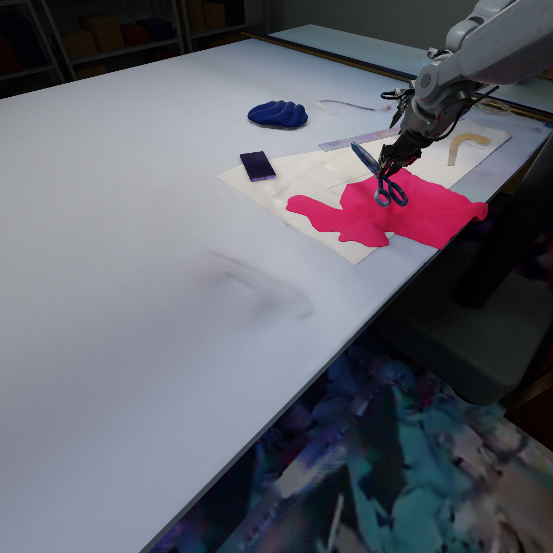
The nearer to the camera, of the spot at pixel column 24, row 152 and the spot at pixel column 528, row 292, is the spot at pixel column 24, row 152.
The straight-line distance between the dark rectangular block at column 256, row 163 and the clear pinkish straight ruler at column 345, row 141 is 33.3 centimetres.
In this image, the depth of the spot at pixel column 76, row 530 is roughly 43.9 centimetres.
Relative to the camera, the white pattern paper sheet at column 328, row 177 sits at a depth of 101.7 centimetres.
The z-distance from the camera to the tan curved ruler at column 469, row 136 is 120.0 centimetres.
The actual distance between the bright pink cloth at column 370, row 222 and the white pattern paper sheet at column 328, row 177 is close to 24.9 centimetres.
